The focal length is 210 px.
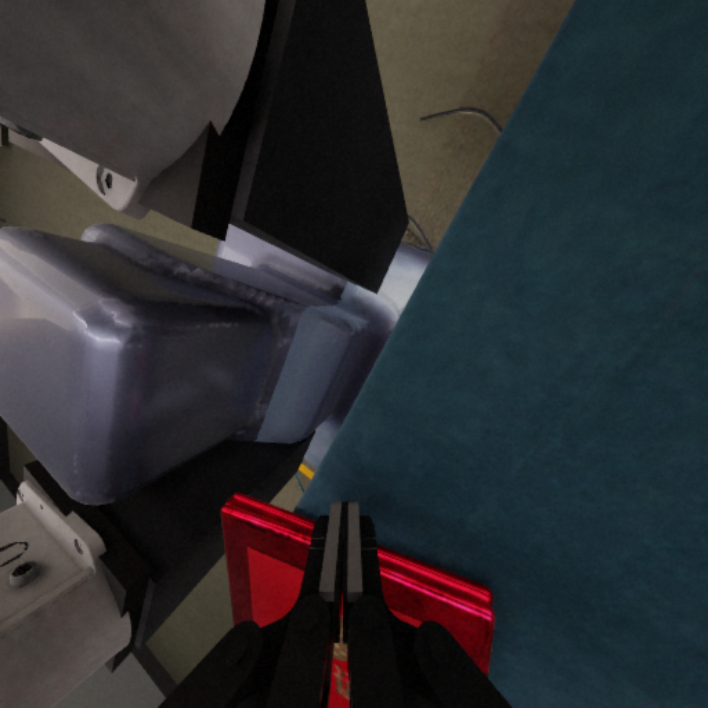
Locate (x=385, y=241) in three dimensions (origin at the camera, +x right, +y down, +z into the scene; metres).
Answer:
(0.049, -0.176, 0.328)

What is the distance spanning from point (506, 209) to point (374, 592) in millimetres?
144

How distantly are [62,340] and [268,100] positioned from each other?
20.1 centimetres

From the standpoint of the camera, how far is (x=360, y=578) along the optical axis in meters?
0.07

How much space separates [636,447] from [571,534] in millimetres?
43

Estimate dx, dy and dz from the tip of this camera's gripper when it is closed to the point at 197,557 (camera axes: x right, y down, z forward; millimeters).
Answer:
(-202, 184, 175)

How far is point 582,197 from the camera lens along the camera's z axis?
7.1cm

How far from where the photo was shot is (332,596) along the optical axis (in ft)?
0.23

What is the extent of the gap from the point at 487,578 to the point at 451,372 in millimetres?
101

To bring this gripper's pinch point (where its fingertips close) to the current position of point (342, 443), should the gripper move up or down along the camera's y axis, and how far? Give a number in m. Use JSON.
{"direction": "up", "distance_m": 0.035}

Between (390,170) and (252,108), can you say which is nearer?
(252,108)

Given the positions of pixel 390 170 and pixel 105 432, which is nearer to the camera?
pixel 105 432

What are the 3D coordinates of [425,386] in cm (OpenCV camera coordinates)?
(3.3, 1.5, 9.7)

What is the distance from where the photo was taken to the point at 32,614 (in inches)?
6.95

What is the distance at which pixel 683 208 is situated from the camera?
0.06 m

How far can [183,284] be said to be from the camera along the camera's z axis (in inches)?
8.88

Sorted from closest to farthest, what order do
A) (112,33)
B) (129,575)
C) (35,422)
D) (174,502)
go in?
(112,33) → (35,422) → (129,575) → (174,502)

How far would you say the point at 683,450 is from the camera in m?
0.07

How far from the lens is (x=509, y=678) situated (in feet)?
0.34

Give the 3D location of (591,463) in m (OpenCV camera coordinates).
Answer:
(0.090, 0.042, 0.080)

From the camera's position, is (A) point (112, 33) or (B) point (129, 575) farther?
(B) point (129, 575)

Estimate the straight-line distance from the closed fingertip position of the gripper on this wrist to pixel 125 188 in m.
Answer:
0.21

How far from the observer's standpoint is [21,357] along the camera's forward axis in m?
0.17

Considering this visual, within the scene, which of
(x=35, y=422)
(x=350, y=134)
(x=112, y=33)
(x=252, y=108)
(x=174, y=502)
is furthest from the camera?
(x=174, y=502)

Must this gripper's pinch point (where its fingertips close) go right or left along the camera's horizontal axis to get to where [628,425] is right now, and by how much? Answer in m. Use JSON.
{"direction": "right", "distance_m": 0.102}

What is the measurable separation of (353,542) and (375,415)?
51 mm

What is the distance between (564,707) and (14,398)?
0.43 m
